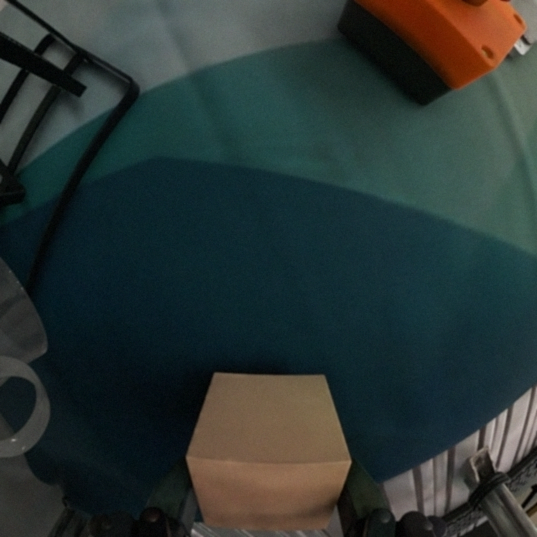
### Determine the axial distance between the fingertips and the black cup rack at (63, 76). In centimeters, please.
0.9 cm

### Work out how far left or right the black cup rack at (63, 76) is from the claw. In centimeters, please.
10.0 cm left

